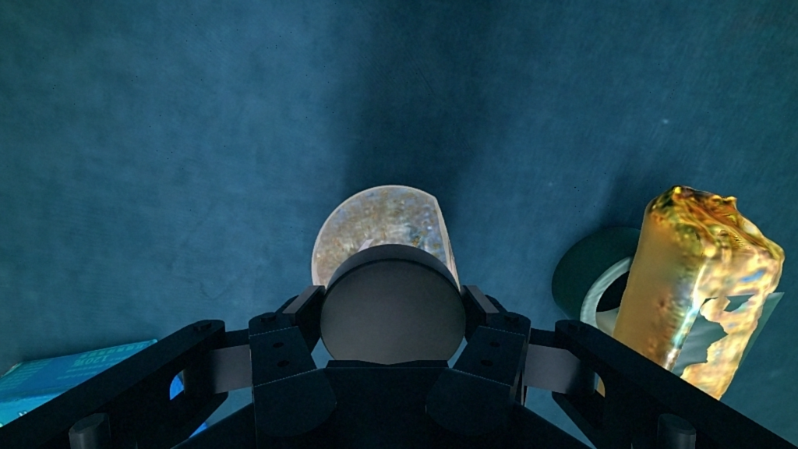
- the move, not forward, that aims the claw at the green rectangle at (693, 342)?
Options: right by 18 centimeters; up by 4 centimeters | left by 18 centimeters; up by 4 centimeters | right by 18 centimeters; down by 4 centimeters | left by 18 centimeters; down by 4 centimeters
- right by 18 centimeters; down by 4 centimeters
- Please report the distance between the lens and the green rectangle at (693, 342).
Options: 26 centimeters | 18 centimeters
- 18 centimeters
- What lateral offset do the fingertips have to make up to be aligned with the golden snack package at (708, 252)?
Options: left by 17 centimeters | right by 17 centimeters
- right by 17 centimeters
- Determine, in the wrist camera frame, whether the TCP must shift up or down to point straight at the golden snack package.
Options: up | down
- up
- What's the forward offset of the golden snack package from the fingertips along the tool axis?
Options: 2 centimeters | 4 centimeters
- 2 centimeters
